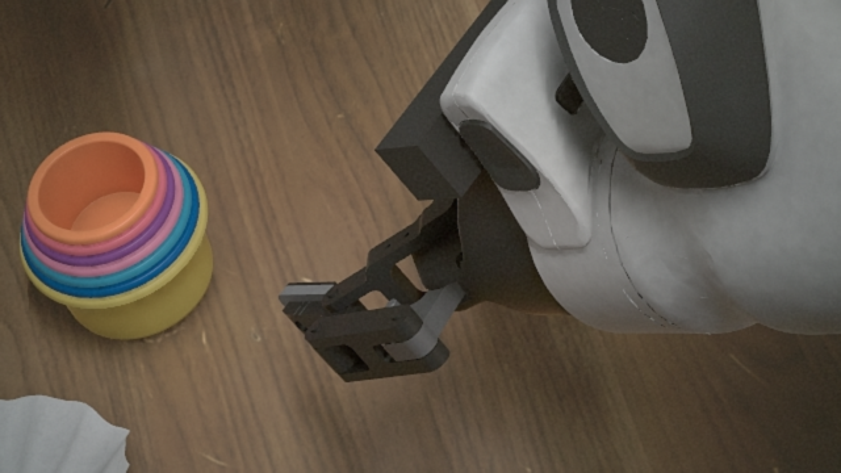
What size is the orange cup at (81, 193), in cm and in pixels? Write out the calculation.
Physical size ≈ 5.9 cm
Opposite edges: (31, 219), (153, 158)
Apparent size = √((153 - 31)² + (219 - 158)²) = 136 px
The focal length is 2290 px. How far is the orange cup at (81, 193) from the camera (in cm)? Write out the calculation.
Distance from the camera = focal length · physical size / apparent size = 2290 · 5.9 / 136 = 99.3 cm
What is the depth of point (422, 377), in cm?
99.9
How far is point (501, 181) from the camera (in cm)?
77.2
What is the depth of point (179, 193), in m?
1.008
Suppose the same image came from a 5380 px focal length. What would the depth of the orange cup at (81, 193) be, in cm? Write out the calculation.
Distance from the camera = focal length · physical size / apparent size = 5380 · 5.9 / 136 = 233.4 cm
